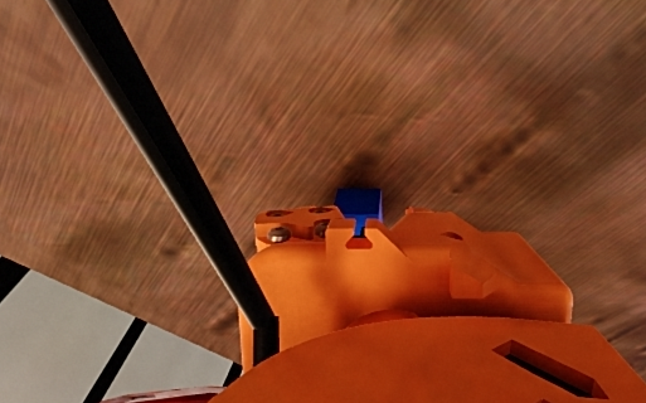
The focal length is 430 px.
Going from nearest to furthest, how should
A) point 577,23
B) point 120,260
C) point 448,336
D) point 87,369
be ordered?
point 448,336
point 577,23
point 120,260
point 87,369

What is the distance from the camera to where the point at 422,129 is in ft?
0.542

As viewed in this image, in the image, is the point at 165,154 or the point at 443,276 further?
the point at 443,276

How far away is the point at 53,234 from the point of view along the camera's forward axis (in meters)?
0.235

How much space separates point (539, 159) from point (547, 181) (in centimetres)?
1.2

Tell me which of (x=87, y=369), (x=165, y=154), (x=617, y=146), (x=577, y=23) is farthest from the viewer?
(x=87, y=369)

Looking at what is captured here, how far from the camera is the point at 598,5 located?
12.7cm

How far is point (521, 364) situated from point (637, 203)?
0.148 meters

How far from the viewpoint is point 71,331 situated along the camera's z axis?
58.5 cm

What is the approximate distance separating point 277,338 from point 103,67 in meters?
0.050

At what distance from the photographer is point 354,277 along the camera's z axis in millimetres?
81

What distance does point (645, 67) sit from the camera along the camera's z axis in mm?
135

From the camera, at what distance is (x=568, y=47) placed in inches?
5.38

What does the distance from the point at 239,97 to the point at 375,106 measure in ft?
0.176

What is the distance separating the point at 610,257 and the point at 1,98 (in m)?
0.273

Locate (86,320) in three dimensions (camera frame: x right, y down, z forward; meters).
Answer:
(-0.293, 0.148, 0.602)

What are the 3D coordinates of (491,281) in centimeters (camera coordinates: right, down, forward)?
(3.1, 1.5, 7.6)

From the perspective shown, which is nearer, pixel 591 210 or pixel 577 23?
pixel 577 23

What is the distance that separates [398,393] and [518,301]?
0.036 metres

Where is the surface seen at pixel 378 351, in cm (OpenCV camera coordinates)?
(0.8, 2.2, 6.3)

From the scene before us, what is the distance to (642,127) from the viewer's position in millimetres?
148

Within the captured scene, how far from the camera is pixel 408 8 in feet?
0.458

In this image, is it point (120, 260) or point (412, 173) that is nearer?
point (412, 173)
